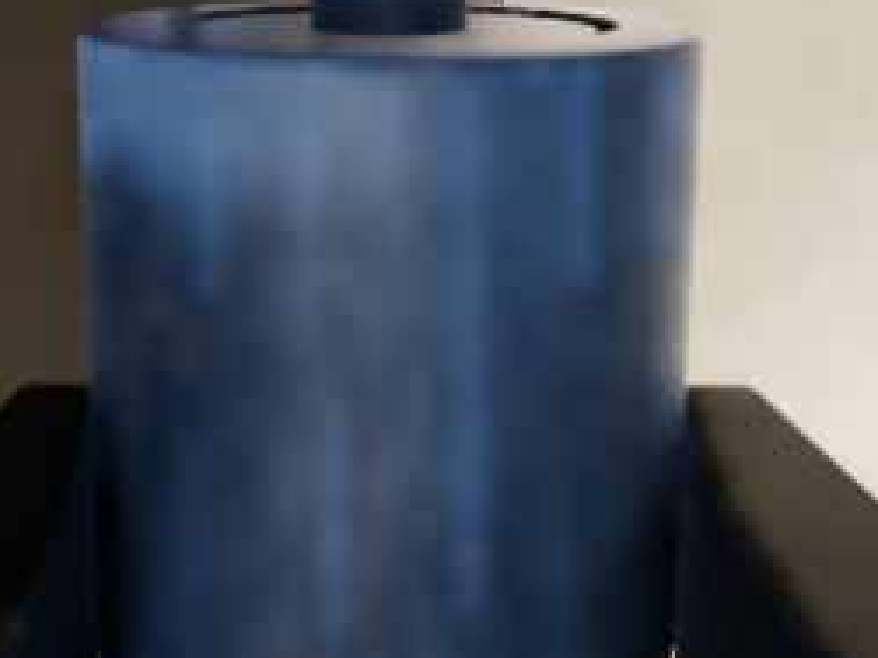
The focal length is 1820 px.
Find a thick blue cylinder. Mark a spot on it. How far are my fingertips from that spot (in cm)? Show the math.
Where the fingertips would meet: pixel (353, 458), depth: about 10.6 cm
Thick blue cylinder: pixel (390, 652), depth: about 8.9 cm
Forward = object depth - fingertip depth = 8.9 - 10.6 = -1.7 cm
Right of the fingertips: about 0.2 cm
Down from the fingertips: about 0.9 cm
Distance = sqrt(forward^2 + right^2 + down^2) = sqrt((-1.7)^2 + 0.2^2 + 0.9^2) = 1.9 cm
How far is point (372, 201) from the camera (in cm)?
8.2
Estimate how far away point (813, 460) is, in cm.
9.3
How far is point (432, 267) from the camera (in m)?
0.083
